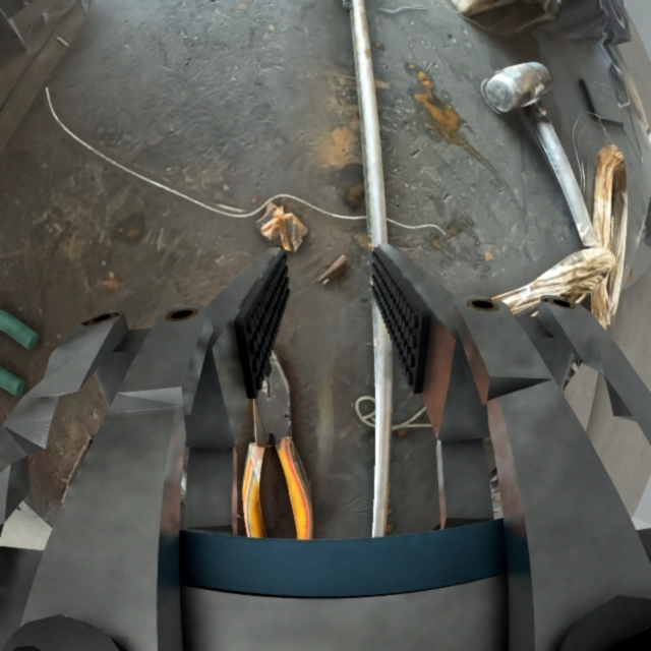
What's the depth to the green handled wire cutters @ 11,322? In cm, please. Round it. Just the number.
16

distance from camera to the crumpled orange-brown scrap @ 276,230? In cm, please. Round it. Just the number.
22

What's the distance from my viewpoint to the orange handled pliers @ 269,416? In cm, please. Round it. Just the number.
23

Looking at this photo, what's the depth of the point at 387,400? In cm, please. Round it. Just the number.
25

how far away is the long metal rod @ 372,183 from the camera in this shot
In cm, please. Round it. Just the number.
23

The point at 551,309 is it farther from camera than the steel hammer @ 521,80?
no

